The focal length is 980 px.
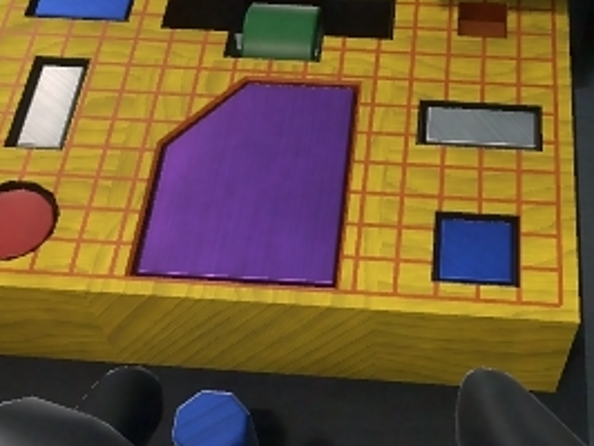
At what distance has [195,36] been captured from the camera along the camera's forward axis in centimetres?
26.9

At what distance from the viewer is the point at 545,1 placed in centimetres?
26.8

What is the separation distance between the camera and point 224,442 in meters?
0.206

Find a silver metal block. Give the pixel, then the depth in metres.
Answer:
(43, 123), 0.256 metres

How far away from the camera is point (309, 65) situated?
10.25 inches

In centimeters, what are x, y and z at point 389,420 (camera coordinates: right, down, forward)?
(2.3, 4.9, 24.0)

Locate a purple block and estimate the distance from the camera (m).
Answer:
(224, 219), 0.235 m

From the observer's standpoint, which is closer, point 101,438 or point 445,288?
point 101,438

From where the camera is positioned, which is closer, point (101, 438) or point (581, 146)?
point (101, 438)

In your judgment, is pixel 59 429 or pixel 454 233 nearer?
pixel 59 429

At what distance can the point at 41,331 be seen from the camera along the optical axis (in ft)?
0.804

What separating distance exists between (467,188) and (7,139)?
11.5cm

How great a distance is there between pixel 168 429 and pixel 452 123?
10.4cm

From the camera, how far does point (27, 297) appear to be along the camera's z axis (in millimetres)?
231

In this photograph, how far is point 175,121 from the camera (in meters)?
0.252

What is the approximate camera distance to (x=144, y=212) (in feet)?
0.780

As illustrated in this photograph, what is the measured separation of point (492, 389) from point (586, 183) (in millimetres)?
186

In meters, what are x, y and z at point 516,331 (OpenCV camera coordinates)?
(0.049, 0.024, 0.218)

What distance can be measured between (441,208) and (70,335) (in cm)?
9.6
